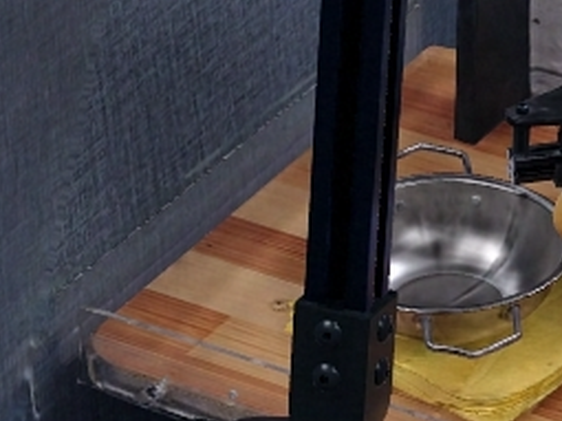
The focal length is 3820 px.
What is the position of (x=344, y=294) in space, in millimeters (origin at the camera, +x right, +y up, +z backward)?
(19, -25, -1138)

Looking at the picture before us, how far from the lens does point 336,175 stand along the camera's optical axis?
1125 millimetres

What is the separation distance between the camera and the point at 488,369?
1.443 meters

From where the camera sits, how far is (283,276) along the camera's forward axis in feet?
4.962

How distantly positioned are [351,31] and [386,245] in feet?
0.226

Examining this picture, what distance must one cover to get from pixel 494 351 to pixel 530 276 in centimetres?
8.6

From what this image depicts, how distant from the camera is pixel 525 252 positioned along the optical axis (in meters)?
1.491

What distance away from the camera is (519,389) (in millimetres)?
1423

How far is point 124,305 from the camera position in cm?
150.0

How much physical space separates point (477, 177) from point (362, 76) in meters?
0.400

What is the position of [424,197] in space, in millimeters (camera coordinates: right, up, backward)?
(56, 5, -1504)

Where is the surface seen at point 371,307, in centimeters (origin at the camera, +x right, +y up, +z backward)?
(2.7, -2.9, -113.4)

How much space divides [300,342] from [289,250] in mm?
390

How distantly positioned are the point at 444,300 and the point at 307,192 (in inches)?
4.18

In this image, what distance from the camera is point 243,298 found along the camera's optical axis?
1500 mm

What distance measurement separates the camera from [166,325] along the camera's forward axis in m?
1.487

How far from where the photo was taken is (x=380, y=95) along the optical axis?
1107 millimetres
